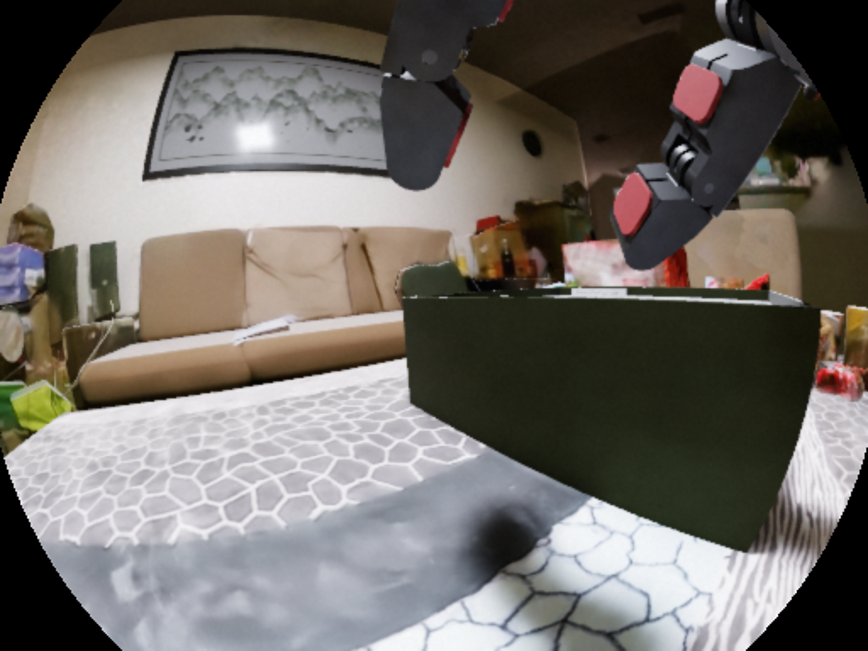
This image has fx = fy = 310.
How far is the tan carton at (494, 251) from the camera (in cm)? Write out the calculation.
Actual span ≈ 37.0 cm
Edges: (473, 253), (527, 248)
Apparent span = √((527 - 473)² + (253 - 248)²) = 54 px
Depth = focal length × actual span / apparent span = 310 × 37.0 / 54 = 212.4 cm
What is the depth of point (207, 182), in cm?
132.1
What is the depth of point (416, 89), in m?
0.096
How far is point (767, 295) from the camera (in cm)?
20.7
